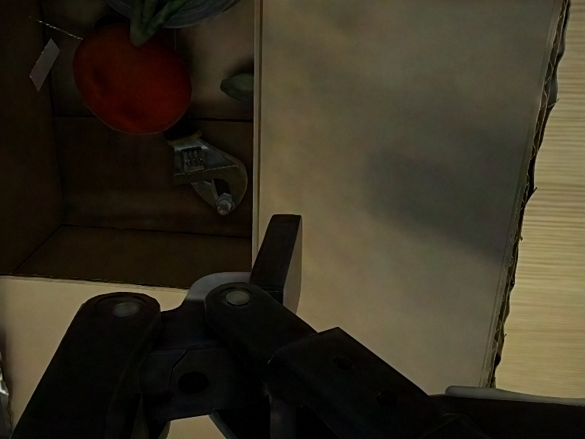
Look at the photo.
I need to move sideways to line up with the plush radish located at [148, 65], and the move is 0.16 metres to the left.
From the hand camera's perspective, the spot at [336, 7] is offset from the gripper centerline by 0.05 metres up.
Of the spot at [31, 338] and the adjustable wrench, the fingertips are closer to the spot at [31, 338].
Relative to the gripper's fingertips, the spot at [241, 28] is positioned 0.12 metres to the left, 0.01 metres up and 0.32 metres forward.
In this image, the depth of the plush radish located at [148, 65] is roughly 0.41 metres.
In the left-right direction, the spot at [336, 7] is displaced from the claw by 0.04 metres to the left.
